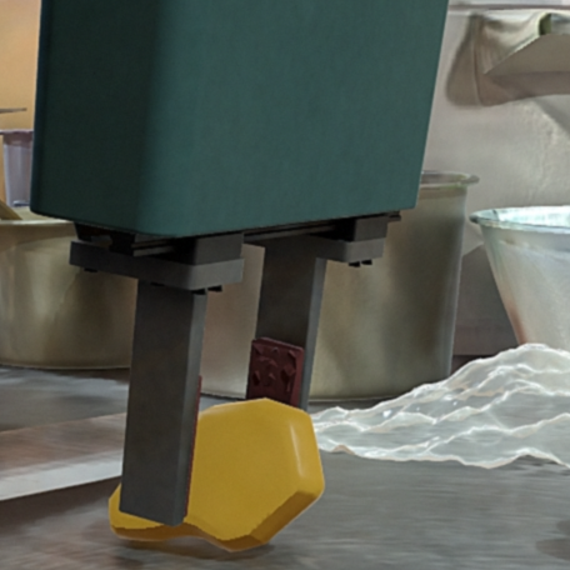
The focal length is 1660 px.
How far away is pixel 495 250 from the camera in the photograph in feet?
2.446

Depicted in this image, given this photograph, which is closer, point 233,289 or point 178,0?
point 178,0

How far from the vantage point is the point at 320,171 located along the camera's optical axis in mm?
447

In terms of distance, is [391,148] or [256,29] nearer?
[256,29]

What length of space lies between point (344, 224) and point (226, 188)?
0.274 feet

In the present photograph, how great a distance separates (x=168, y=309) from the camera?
0.430 metres

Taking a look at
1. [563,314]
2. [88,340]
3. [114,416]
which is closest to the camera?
[114,416]

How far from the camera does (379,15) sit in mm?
460

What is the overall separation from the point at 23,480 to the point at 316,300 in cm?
11.4

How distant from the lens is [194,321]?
1.403 feet

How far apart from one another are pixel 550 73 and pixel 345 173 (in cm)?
40.2

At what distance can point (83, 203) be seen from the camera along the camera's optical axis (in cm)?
39.3

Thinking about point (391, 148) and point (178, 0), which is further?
point (391, 148)

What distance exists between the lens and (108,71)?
0.385m

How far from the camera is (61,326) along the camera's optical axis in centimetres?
81.2

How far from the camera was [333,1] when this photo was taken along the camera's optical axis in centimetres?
43.4

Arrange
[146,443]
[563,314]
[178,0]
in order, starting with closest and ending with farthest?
[178,0] < [146,443] < [563,314]

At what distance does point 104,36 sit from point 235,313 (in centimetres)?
34.5

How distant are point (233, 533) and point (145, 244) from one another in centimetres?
10.0

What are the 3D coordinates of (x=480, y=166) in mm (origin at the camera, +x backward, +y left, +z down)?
(-839, -99, -60)

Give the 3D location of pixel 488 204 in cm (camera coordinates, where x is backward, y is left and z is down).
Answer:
(-84.2, -10.3, -4.1)

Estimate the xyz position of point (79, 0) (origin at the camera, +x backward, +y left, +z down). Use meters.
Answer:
(-0.387, 0.048, -0.066)
